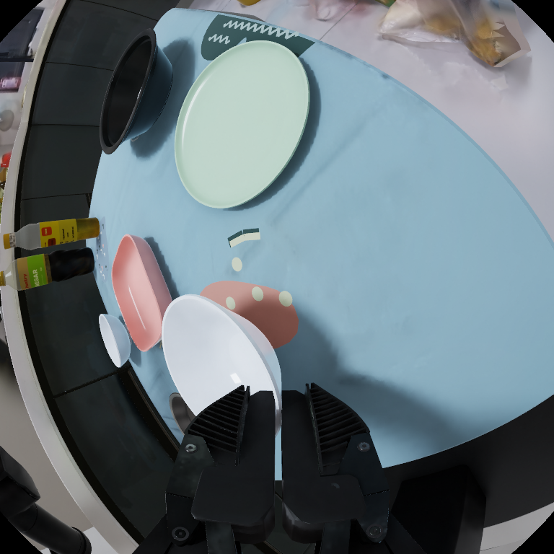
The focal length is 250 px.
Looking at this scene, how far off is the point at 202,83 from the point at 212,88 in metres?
0.015

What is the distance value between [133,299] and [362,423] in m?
0.334

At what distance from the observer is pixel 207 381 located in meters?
0.182

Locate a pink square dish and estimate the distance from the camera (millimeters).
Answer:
(140, 267), 290 millimeters

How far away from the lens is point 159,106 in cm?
20.2

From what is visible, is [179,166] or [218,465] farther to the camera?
[179,166]

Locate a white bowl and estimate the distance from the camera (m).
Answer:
(119, 332), 0.345 m

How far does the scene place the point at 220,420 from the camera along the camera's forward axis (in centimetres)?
9.8

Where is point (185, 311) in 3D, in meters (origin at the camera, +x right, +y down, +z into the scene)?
(-0.062, 0.024, 0.160)

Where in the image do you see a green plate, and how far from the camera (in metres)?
(264, 101), 0.143 metres

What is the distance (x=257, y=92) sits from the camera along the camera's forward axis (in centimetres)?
14.5

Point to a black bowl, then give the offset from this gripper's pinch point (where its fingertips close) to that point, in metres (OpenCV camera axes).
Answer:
[146,91], offset (-0.124, -0.245, 0.036)

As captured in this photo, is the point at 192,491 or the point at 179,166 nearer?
the point at 192,491

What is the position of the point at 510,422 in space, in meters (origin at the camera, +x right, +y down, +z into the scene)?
(0.362, 0.225, 0.217)

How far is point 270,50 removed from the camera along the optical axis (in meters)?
0.126

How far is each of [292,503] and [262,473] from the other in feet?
0.057

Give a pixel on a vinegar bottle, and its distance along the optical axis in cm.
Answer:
(35, 272), 33.4 cm

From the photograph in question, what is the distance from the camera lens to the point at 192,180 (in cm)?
19.5

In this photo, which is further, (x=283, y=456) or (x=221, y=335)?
(x=221, y=335)

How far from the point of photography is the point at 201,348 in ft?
0.604

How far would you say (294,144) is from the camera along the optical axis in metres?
0.130

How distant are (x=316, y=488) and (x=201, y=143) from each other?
0.235 m

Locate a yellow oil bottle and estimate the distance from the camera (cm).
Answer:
[53, 229], 31.4 cm
